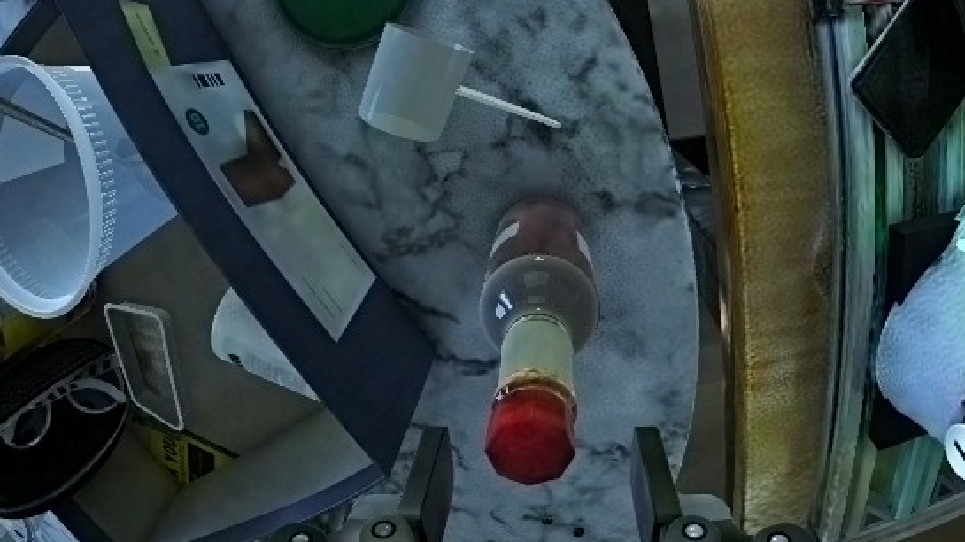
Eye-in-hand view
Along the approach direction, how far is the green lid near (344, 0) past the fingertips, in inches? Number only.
6.3
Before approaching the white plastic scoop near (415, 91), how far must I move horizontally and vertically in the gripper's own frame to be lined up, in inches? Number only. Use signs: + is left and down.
2.4, -3.7
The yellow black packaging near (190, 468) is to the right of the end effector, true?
Nope.
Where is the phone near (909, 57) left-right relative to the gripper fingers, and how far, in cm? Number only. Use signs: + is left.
-20.7
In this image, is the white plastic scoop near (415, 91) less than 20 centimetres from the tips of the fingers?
Yep.
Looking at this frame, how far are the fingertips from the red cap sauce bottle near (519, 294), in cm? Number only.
6.6
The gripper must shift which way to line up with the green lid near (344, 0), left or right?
left
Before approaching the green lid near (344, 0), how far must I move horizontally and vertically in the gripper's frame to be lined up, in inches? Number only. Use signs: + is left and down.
4.2, -5.6
